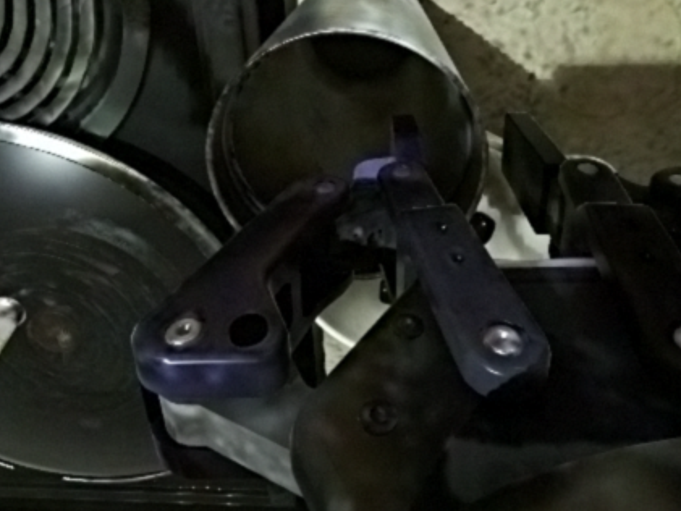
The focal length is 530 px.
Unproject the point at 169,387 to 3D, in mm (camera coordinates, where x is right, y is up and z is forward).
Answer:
(-25, -16, 87)

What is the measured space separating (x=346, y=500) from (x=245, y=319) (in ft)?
0.096

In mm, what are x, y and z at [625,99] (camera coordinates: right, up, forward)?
(180, 103, 315)

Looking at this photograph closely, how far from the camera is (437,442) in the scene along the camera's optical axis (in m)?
0.075

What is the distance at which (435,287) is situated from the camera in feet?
0.286

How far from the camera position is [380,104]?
26.8 centimetres

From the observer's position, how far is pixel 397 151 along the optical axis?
5.51 inches

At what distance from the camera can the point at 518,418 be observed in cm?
7.7

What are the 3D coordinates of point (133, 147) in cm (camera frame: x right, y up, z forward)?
(-12.2, 7.0, 30.6)

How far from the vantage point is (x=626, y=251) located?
0.303 feet

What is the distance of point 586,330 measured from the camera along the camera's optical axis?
0.088 metres

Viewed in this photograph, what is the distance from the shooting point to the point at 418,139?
0.143 meters

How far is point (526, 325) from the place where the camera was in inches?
3.12
